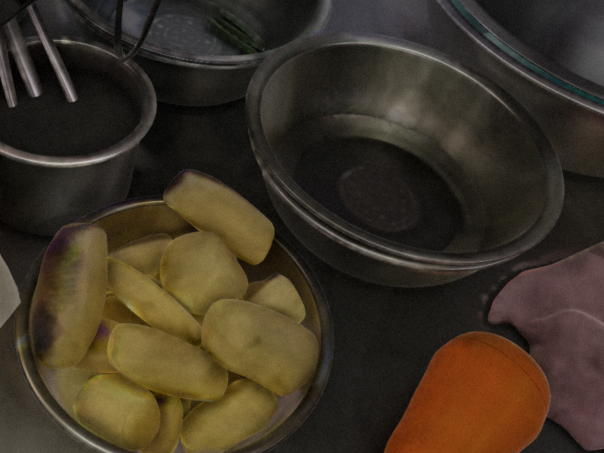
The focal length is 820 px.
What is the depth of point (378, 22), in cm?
84.7
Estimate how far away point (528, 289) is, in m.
0.617
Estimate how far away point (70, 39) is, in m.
0.589
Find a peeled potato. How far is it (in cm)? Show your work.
Position in the image: (64, 337)
Edges: (55, 369), (84, 222)
Size in the image = √((84 − 55)² + (369 − 222)²) = 150 px
True size ≈ 8.2 cm
Distance from the camera = focal length × true size / size in the image = 820 × 8.2 / 150 = 44.8 cm
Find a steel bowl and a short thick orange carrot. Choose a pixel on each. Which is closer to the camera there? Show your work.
Steel bowl: at (472, 166), depth ≈ 66.1 cm
Short thick orange carrot: at (447, 422), depth ≈ 46.3 cm
Comparison: 46.3 < 66.1
Closer to the camera: short thick orange carrot
